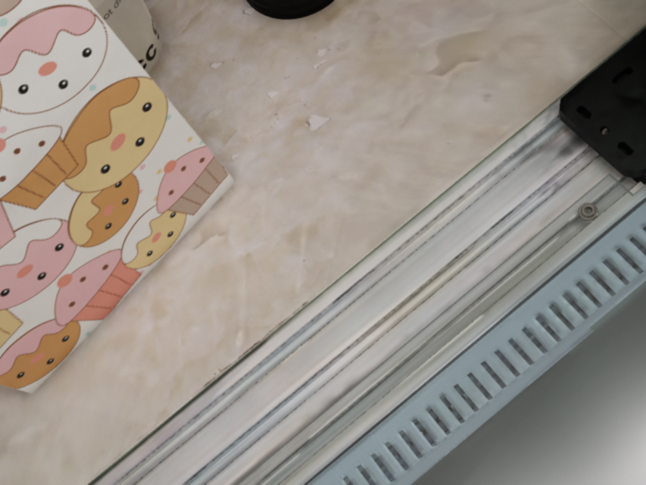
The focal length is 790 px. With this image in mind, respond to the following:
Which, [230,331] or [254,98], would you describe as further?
[254,98]

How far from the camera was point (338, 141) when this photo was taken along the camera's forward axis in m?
0.556

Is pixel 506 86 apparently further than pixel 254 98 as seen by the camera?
No

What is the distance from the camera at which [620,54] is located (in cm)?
51.1

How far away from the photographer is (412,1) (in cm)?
58.1

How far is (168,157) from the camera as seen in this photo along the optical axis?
1.604 ft

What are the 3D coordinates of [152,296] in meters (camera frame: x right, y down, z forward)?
(-0.118, 0.037, 0.549)

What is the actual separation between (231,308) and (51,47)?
22.1cm

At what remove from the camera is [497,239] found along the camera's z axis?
519 mm

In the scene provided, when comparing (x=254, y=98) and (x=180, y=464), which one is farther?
(x=254, y=98)

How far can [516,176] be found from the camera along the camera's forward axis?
521 millimetres

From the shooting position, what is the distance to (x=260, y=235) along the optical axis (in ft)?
1.790

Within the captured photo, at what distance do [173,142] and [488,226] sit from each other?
0.678 ft

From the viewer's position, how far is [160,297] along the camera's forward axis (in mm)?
547

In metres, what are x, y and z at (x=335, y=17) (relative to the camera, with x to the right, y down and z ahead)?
(0.009, -0.168, 0.591)

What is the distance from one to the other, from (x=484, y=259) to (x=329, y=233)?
105 mm

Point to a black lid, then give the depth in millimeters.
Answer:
(283, 8), 587 millimeters

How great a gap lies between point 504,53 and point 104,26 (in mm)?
285
